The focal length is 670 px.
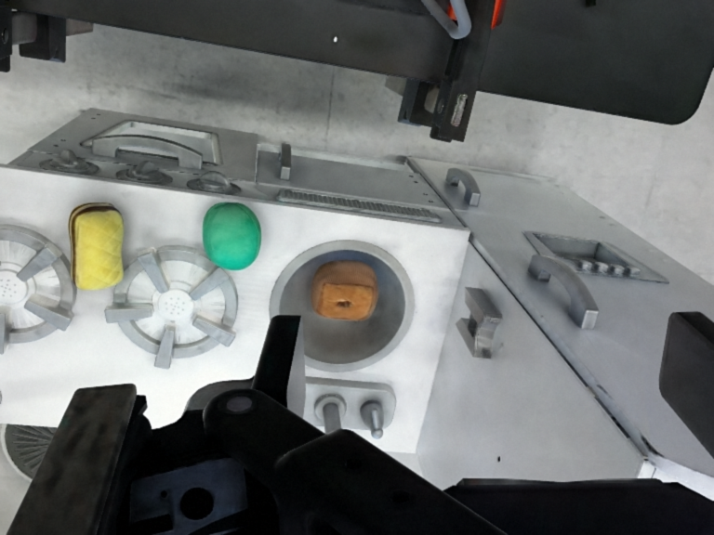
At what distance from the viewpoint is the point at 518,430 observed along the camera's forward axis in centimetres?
57.2

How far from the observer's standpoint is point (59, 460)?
9.1 cm

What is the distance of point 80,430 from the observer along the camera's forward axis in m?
0.10

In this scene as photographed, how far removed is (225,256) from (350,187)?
0.24 metres

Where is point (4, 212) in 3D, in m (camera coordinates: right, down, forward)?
(-0.355, -0.056, 0.675)

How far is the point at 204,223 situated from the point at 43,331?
0.723 feet

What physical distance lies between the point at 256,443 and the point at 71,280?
660 millimetres

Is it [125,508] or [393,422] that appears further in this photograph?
[393,422]

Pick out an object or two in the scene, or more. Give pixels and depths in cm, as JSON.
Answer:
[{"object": "yellow plush toy", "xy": [105, 264], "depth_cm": 66.1}, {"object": "toy oven door", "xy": [195, 155], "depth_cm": 79.0}, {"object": "brown plush toy", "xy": [336, 300], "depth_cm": 76.2}, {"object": "cabinet door", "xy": [403, 185], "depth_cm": 91.0}, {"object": "stove knob", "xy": [146, 169], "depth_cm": 72.0}, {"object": "green plush toy", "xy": [240, 241], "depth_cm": 65.9}]

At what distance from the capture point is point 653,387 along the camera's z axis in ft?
1.55

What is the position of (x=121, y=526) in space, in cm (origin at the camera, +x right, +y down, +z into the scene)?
(-3.8, 4.2, 10.8)

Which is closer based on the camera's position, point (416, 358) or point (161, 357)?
point (161, 357)

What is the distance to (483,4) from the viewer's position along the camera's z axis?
378 millimetres

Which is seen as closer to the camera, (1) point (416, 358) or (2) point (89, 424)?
(2) point (89, 424)

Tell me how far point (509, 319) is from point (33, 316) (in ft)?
1.63

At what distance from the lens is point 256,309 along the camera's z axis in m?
0.75

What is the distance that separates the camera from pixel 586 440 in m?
0.47

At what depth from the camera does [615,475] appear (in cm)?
42.7
